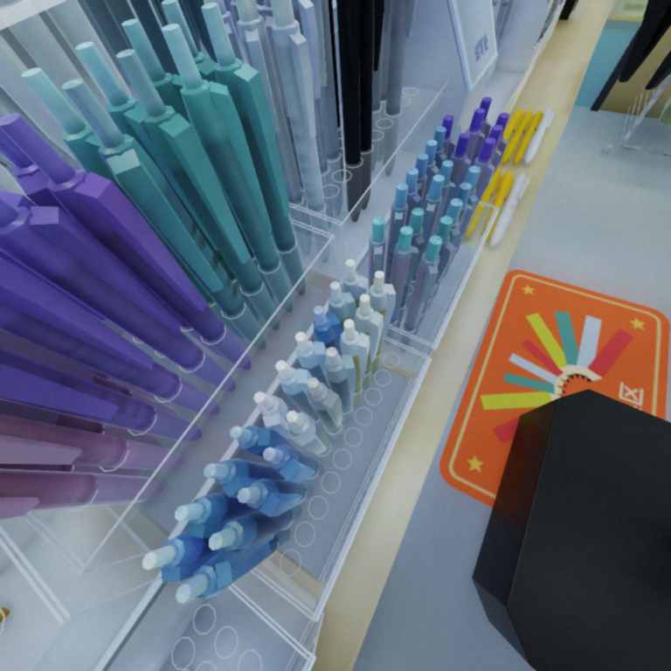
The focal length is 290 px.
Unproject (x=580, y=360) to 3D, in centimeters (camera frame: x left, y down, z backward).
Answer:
(-88.3, 9.0, -104.5)

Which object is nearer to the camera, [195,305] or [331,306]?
[195,305]

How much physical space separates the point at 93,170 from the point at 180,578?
0.142m

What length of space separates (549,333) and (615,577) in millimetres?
757

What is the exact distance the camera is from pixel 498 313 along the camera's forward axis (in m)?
1.160

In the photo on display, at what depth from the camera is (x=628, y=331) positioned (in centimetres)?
107.9

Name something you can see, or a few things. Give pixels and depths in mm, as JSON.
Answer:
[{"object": "purple ballpoint pen", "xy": [42, 225], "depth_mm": 67}, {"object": "teal ballpoint pen", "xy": [197, 175], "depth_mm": 92}]

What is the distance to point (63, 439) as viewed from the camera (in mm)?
94

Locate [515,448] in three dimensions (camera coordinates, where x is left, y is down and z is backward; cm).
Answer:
(-53.6, 33.8, -86.6)

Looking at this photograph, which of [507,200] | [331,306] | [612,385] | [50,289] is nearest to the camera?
[50,289]

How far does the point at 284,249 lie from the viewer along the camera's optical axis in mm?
161

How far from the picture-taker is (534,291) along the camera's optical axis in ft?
3.910

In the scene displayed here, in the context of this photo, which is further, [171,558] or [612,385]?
[612,385]

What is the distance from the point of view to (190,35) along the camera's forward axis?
0.095 metres

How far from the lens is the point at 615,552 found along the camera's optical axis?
60.5 centimetres

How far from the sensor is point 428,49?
20.9cm

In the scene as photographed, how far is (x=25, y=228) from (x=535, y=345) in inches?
51.48

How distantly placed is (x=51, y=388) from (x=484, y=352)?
119.5cm
